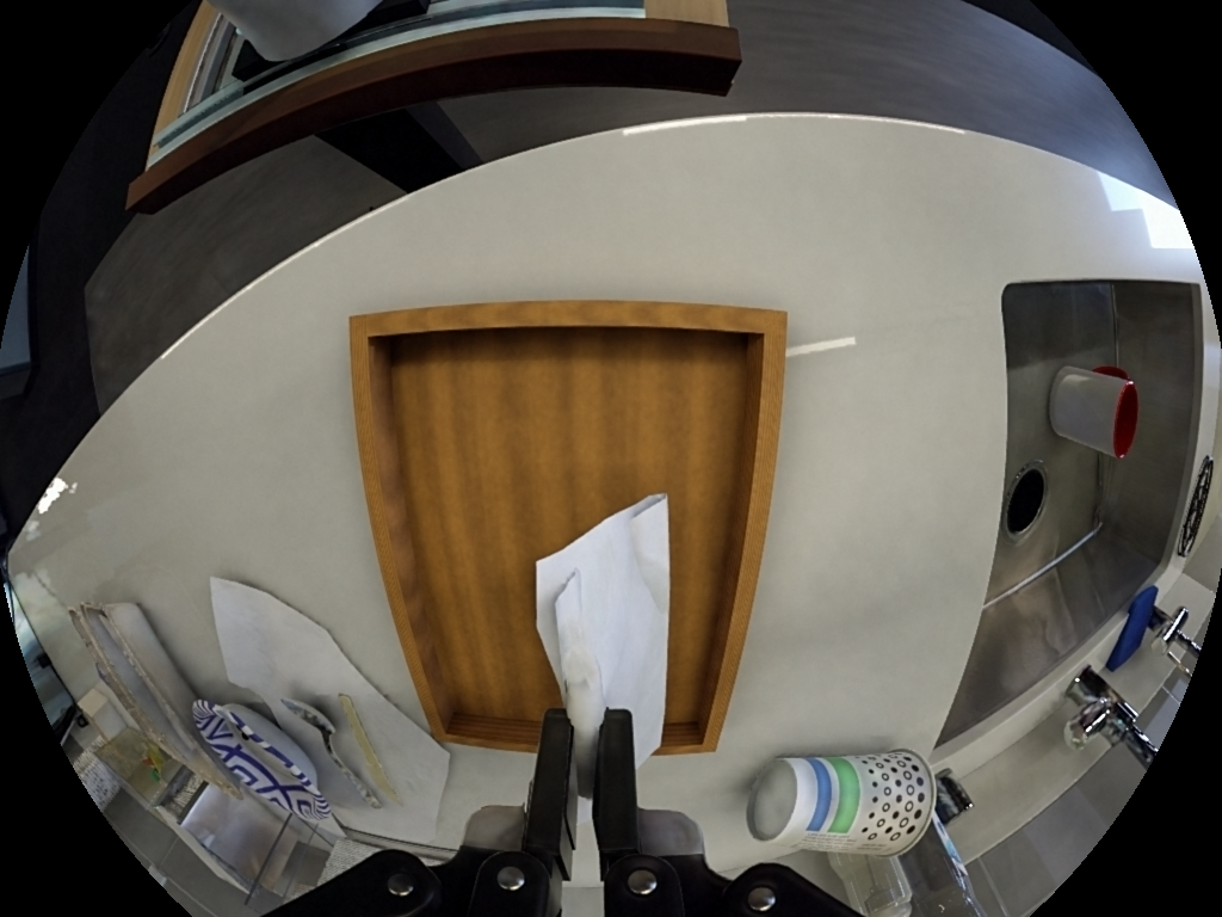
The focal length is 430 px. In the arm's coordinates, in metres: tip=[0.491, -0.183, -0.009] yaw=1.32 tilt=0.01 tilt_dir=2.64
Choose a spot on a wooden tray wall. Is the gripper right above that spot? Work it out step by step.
Wooden tray wall: at (734, 626)
Where the gripper would land: (596, 567)
Offset right in the picture ≈ 0.056 m
Offset up in the picture ≈ -0.020 m
Picture right, in the arm's axes = (cos(yaw), sin(yaw)) = (cos(1.32), sin(1.32)) = (0.248, 0.969)
Picture up, in the arm's axes = (-sin(yaw), cos(yaw)) = (-0.969, 0.248)
Move = offset right * picture right + offset up * picture up = 0.056 * (0.248, 0.969) + (-0.020) * (-0.969, 0.248) = (0.033, 0.049) m
Goal = tip + move = (0.491, -0.183) + (0.033, 0.049) = (0.524, -0.134) m
Length of the move = sqrt(0.033^2 + 0.049^2) = 0.059 m
Lined up (within 0.02 m)? 0.059 >= 0.02, so no
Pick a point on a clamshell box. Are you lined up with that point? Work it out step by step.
Clamshell box: at (185, 689)
Where the gripper would land: (596, 567)
Offset right in the picture ≈ -0.401 m
Offset up in the picture ≈ -0.182 m
Picture right, in the arm's axes = (cos(yaw), sin(yaw)) = (cos(1.32), sin(1.32)) = (0.248, 0.969)
Picture up, in the arm's axes = (-sin(yaw), cos(yaw)) = (-0.969, 0.248)
Move = offset right * picture right + offset up * picture up = -0.401 * (0.248, 0.969) + (-0.182) * (-0.969, 0.248) = (0.077, -0.434) m
Goal = tip + move = (0.491, -0.183) + (0.077, -0.434) = (0.568, -0.617) m
Length of the move = sqrt(0.077^2 + (-0.434)^2) = 0.441 m
Lined up (within 0.02 m)? 0.441 >= 0.02, so no
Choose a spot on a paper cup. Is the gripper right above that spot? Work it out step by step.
Paper cup: at (797, 792)
Where the gripper would land: (596, 567)
Offset right in the picture ≈ 0.114 m
Offset up in the picture ≈ -0.146 m
Picture right, in the arm's axes = (cos(yaw), sin(yaw)) = (cos(1.32), sin(1.32)) = (0.248, 0.969)
Picture up, in the arm's axes = (-sin(yaw), cos(yaw)) = (-0.969, 0.248)
Move = offset right * picture right + offset up * picture up = 0.114 * (0.248, 0.969) + (-0.146) * (-0.969, 0.248) = (0.170, 0.074) m
Goal = tip + move = (0.491, -0.183) + (0.170, 0.074) = (0.661, -0.109) m
Length of the move = sqrt(0.170^2 + 0.074^2) = 0.185 m
Lined up (within 0.02 m)? 0.185 >= 0.02, so no
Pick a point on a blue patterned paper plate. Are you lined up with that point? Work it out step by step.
Blue patterned paper plate: at (273, 752)
Where the gripper would land: (596, 567)
Offset right in the picture ≈ -0.245 m
Offset up in the picture ≈ -0.173 m
Picture right, in the arm's axes = (cos(yaw), sin(yaw)) = (cos(1.32), sin(1.32)) = (0.248, 0.969)
Picture up, in the arm's axes = (-sin(yaw), cos(yaw)) = (-0.969, 0.248)
Move = offset right * picture right + offset up * picture up = -0.245 * (0.248, 0.969) + (-0.173) * (-0.969, 0.248) = (0.107, -0.280) m
Goal = tip + move = (0.491, -0.183) + (0.107, -0.280) = (0.598, -0.463) m
Length of the move = sqrt(0.107^2 + (-0.280)^2) = 0.300 m
Lined up (within 0.02 m)? 0.300 >= 0.02, so no
